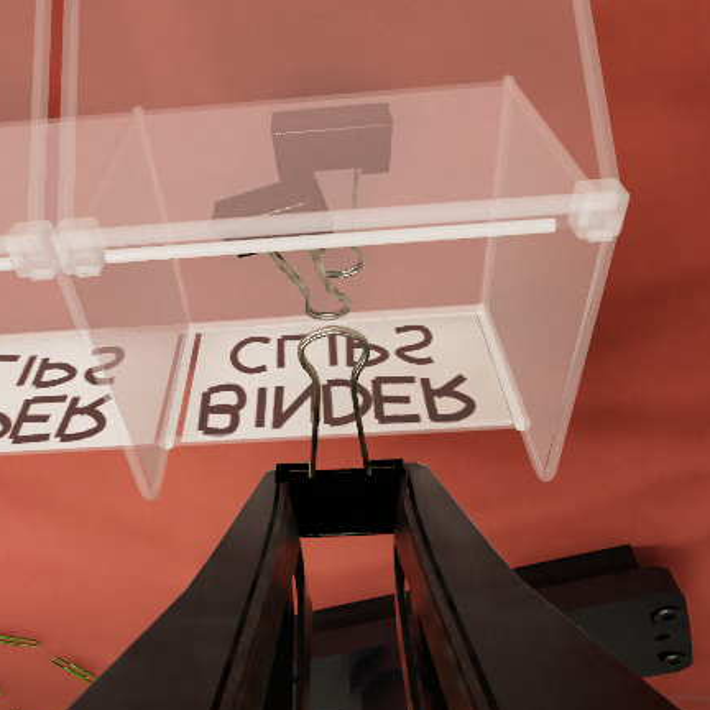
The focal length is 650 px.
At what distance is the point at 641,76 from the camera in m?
0.140

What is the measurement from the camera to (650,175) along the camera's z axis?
15.5cm

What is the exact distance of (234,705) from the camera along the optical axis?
52mm

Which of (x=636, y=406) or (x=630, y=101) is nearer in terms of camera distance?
(x=630, y=101)

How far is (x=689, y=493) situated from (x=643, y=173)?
0.438 feet

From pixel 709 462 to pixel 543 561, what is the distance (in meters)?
0.074

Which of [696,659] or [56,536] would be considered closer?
[56,536]

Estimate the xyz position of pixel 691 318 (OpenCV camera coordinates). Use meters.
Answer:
(0.090, -0.010, 0.185)

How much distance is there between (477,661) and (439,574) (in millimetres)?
14

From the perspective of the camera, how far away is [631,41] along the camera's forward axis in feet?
0.443

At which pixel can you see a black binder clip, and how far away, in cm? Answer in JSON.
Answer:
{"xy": [342, 507], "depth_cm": 9.8}

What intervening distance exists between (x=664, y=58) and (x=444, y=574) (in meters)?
0.121

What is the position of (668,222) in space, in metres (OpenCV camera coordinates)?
(0.075, -0.033, 0.164)

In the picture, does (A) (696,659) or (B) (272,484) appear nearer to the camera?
(B) (272,484)

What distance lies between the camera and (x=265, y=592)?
68mm

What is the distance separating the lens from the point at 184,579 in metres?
0.263

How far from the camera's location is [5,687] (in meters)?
0.324

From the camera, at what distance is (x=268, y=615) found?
0.069 m
